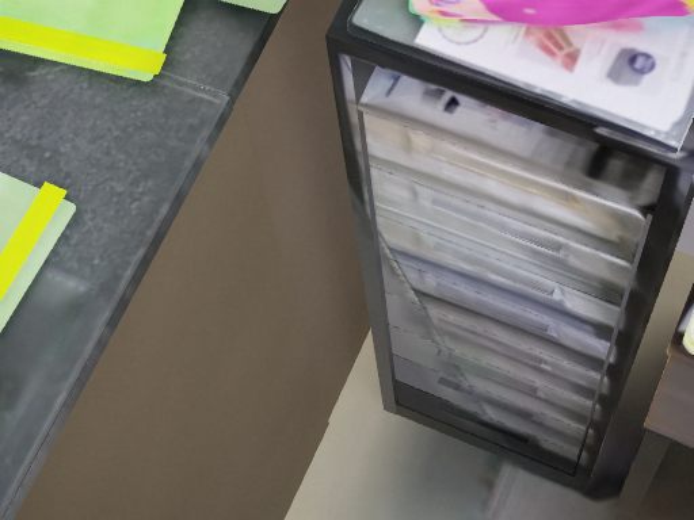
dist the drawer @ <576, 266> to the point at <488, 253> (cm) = 8.8
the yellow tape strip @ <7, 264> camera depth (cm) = 96.1
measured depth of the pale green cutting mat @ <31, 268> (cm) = 96.0
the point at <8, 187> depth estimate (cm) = 98.7
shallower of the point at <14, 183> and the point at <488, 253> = point at <14, 183>
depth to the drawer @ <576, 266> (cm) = 114.5
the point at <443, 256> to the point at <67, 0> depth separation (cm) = 20.4
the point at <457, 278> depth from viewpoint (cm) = 128.0
